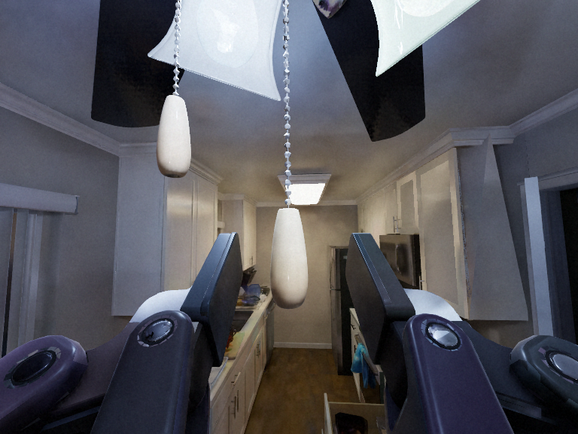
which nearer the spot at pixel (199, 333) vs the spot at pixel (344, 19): the spot at pixel (199, 333)
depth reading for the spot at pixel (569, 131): 102.6 cm
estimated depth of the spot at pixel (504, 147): 136.0 cm
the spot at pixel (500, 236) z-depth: 126.1 cm
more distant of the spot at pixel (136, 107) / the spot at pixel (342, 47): the spot at pixel (136, 107)
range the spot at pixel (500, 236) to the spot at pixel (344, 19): 148.1 cm
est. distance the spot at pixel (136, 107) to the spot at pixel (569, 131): 168.6 cm
